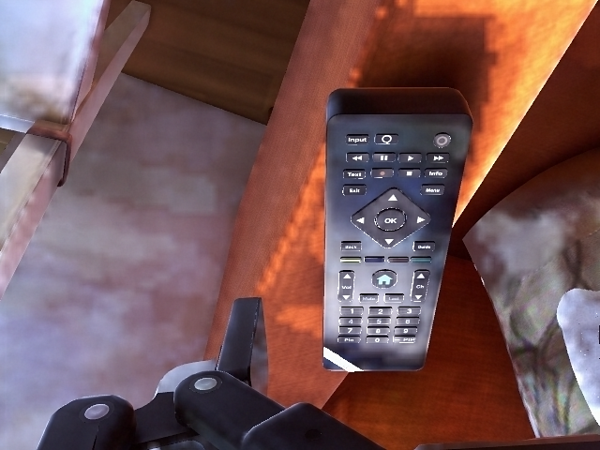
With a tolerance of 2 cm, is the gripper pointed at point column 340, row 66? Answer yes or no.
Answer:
No.
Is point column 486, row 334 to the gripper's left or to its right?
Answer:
Right.
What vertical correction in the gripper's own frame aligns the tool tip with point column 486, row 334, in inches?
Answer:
6.4 in down.
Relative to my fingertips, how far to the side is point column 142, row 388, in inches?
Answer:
6.8 in to the left.
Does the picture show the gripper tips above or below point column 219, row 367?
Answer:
Above.
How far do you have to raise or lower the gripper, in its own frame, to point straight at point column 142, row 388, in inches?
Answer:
9.5 in down.
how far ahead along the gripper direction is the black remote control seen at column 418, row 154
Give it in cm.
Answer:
About 8.0 cm.
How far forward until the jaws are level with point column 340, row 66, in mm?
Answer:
About 149 mm.
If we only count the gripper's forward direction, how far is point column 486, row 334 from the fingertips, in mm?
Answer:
About 288 mm.
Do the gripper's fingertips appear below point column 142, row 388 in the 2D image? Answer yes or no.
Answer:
No.
